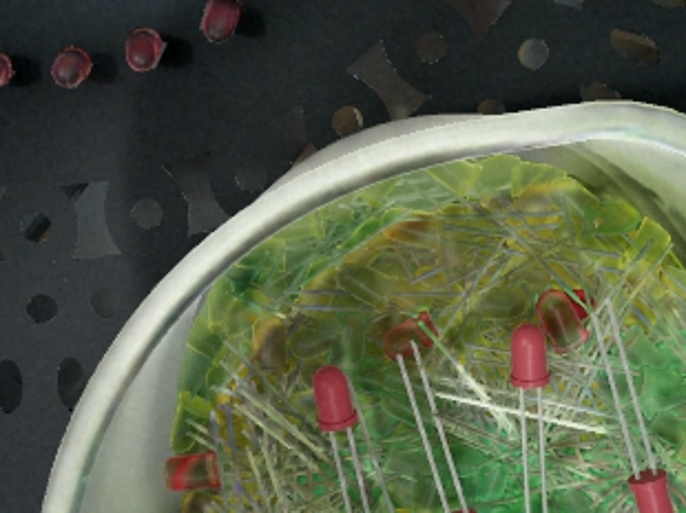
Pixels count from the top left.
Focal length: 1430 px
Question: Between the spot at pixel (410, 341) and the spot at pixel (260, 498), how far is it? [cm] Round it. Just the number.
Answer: 3

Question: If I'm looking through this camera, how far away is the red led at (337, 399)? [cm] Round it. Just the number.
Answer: 20

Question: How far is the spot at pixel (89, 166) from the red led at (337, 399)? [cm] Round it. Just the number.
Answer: 6

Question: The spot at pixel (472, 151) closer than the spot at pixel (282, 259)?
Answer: yes

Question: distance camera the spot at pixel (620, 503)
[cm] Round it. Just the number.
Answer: 22

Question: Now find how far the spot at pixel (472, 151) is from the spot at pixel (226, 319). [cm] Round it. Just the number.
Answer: 7

